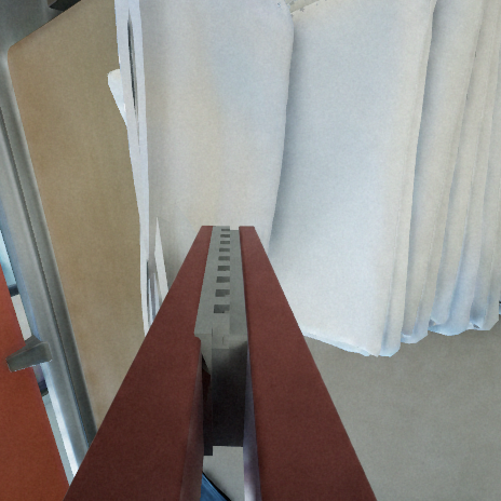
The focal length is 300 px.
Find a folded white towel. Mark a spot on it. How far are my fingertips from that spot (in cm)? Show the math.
Where the fingertips would meet: at (227, 263), depth ≈ 7.6 cm
Folded white towel: at (327, 244), depth ≈ 14.3 cm
Ahead = object depth - fingertip depth = 14.3 - 7.6 = 6.7 cm
Right of the fingertips ≈ 4.9 cm
Down from the fingertips ≈ -0.4 cm
Total distance = √(ahead² + right² + down²) = √(6.7² + 4.9² + (-0.4)²) = 8.3 cm
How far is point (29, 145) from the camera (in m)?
0.549
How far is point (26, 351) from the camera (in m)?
0.661
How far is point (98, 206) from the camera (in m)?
0.449
